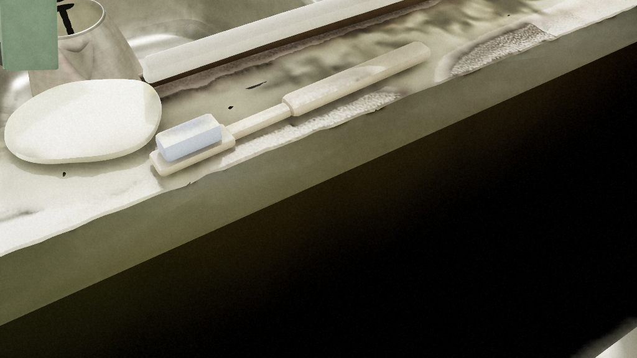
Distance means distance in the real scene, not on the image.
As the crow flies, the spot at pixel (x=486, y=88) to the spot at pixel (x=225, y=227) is 5.6 inches.
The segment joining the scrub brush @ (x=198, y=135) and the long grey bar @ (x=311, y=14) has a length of 3.0 inches.
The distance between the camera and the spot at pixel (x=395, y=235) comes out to 11.0 inches.
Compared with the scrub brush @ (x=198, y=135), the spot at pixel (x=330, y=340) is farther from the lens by 4.4 inches.
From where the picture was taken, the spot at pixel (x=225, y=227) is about 7.9 inches away.
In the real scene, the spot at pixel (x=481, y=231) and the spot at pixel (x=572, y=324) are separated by 19.8 inches, point to point.
